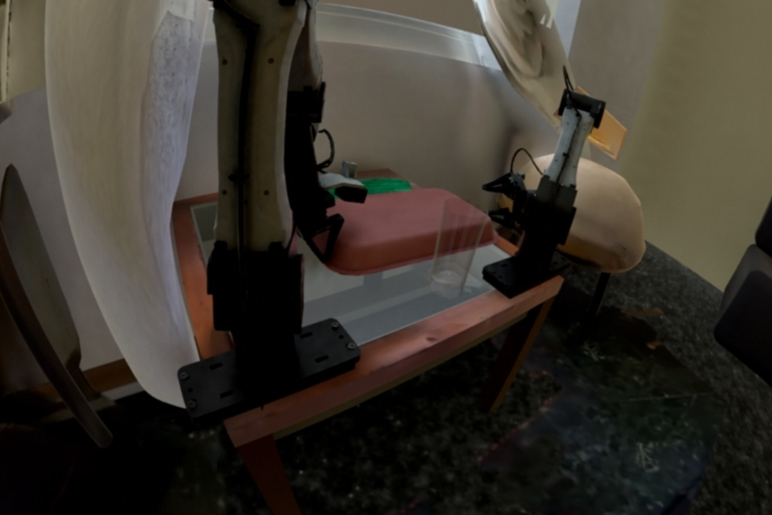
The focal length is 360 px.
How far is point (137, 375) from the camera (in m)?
0.572
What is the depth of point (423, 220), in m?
0.645
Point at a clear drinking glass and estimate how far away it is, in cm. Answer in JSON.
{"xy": [459, 249], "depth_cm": 47.8}
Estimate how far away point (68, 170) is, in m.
0.323
